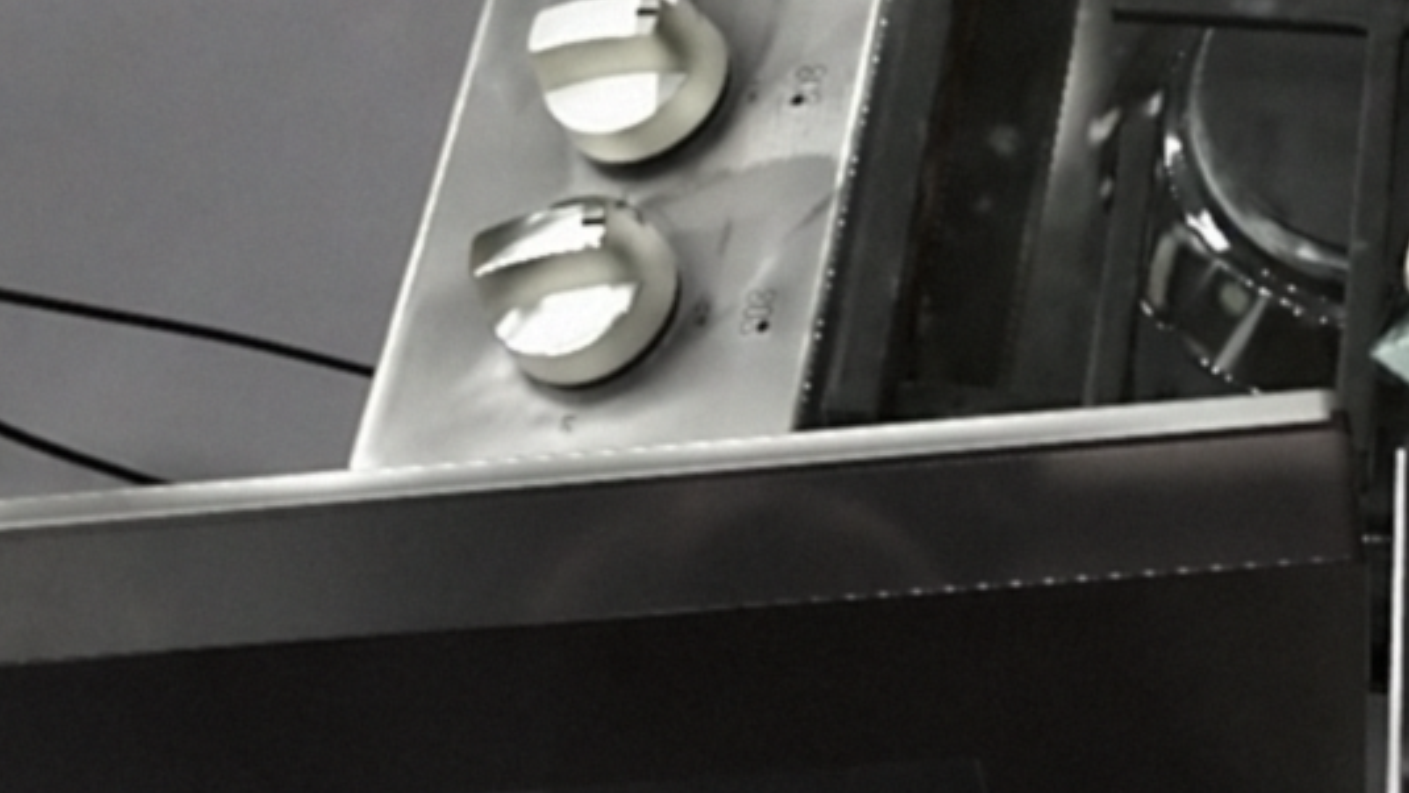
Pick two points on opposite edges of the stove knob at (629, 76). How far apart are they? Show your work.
True span ≈ 5.1 cm
Edge pixels: (548, 104), (723, 45)
Apparent span = √((723 - 548)² + (104 - 45)²) = 185 px
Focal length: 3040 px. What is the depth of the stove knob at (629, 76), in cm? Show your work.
Distance from the camera = focal length × true span / apparent span = 3040 × 5.1 / 185 = 83.8 cm
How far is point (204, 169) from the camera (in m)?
1.98
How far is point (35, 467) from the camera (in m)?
1.86
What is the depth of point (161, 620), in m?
0.49
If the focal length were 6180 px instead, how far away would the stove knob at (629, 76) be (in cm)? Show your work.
Distance from the camera = focal length × true span / apparent span = 6180 × 5.1 / 185 = 170.4 cm
